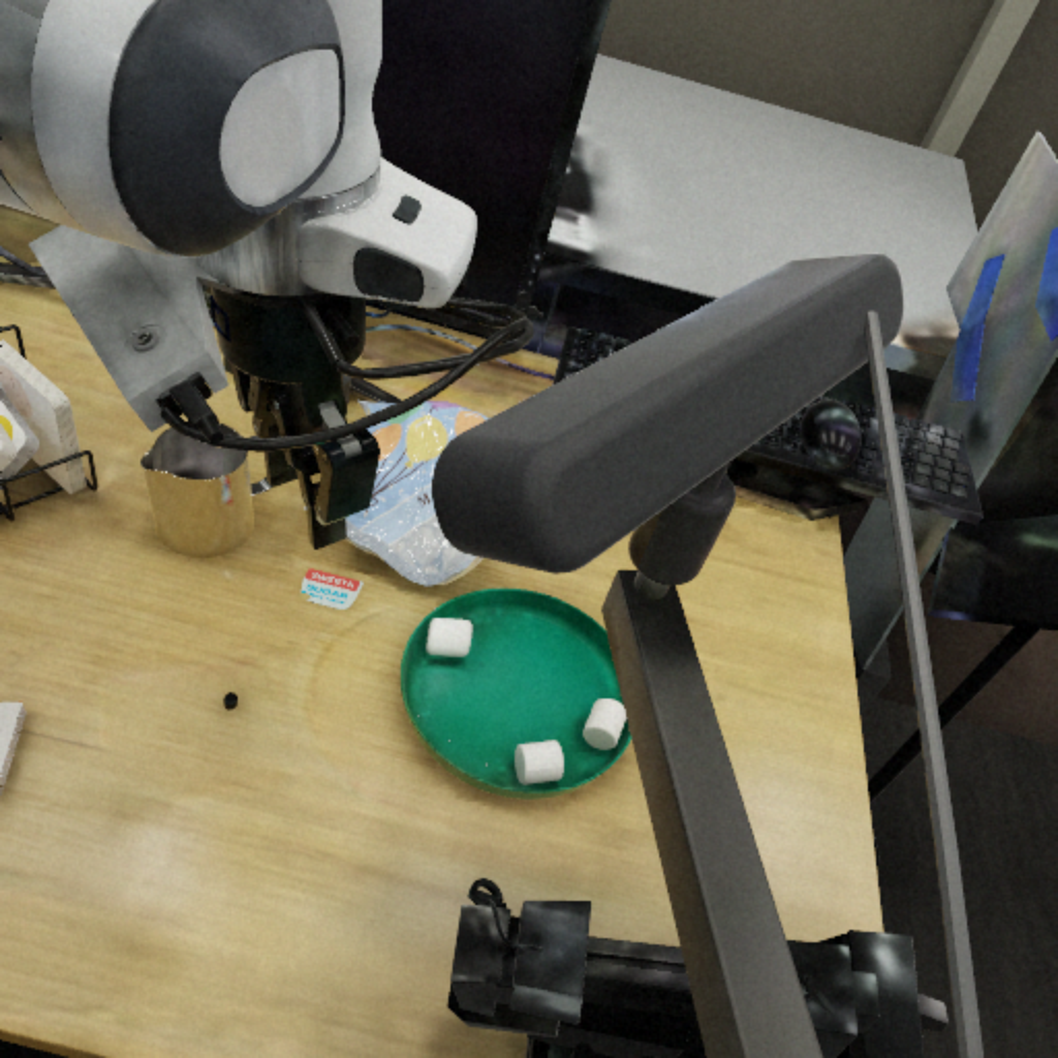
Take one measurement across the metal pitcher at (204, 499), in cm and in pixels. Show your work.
Real size ~ 8.9 cm
Endpoints: (145, 481), (253, 515)
Apparent size = sqrt((253 - 145)**2 + (515 - 481)**2) = 113 px
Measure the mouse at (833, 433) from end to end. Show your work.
Real size ~ 5.8 cm
Endpoints: (805, 448), (857, 422)
Apparent size = sqrt((857 - 805)**2 + (448 - 422)**2) = 58 px
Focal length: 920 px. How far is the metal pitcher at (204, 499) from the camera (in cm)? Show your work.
Depth = focal length * real size / apparent size = 920 * 8.9 / 113 = 72.5 cm
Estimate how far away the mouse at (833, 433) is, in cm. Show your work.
Depth = focal length * real size / apparent size = 920 * 5.8 / 58 = 92.0 cm
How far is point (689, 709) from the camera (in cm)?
26.8
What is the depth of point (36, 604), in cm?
68.4
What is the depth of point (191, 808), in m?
0.60
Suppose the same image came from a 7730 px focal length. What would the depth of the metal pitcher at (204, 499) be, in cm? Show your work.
Depth = focal length * real size / apparent size = 7730 * 8.9 / 113 = 608.8 cm
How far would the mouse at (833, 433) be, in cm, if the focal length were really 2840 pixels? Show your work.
Depth = focal length * real size / apparent size = 2840 * 5.8 / 58 = 284.0 cm
